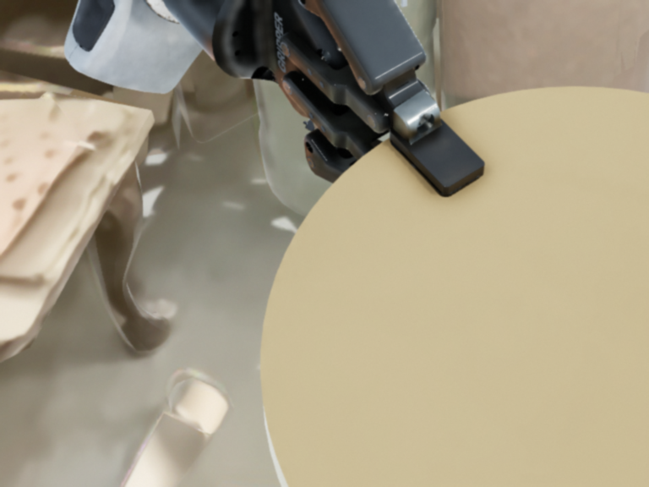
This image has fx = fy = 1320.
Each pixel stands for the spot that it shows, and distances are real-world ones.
Q: Say how far the spot at pixel column 97, row 76 is from the spot at pixel column 381, row 380.
A: roughly 241 mm
Q: Kindly provide the distance between the spot at pixel column 122, row 268 and the spot at pixel column 411, row 436.
A: roughly 1350 mm
Q: camera to the spot at pixel column 122, row 268 distance pls
A: roughly 1784 mm
Q: what depth is the spot at pixel column 283, row 350 at
A: roughly 488 mm
